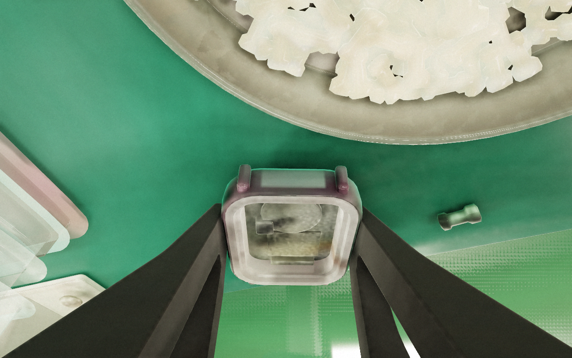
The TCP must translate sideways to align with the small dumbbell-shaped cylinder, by 5.5 cm to the right.
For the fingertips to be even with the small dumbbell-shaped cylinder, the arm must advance 0.7 cm.
